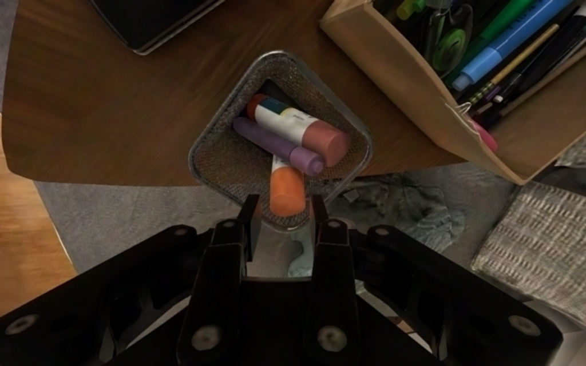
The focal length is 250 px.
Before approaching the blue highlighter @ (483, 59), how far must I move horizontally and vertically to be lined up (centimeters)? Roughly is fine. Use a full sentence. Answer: Aiming the tool tip at the blue highlighter @ (483, 59) without moving forward requires 16cm right and 9cm up.
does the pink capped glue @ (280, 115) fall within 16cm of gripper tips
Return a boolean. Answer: true
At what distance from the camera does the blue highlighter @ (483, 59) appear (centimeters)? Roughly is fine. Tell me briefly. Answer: The depth of the blue highlighter @ (483, 59) is 20cm.
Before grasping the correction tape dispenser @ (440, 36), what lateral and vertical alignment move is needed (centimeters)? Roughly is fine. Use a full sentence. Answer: The gripper is lined up with the correction tape dispenser @ (440, 36) once it moves 11cm right and 11cm up.
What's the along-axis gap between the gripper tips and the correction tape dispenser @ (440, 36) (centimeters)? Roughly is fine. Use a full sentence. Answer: The gripper's remaining advance to be level with the correction tape dispenser @ (440, 36) is 7cm.
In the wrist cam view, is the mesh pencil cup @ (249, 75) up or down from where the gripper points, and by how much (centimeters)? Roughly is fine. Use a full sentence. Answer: The TCP, moving up or down in the tool frame to center on the mesh pencil cup, needs to go 8cm up.
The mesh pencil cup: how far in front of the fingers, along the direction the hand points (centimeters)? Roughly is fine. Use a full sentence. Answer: Along where the gripper points, the separation between its tips and the mesh pencil cup is 1cm.
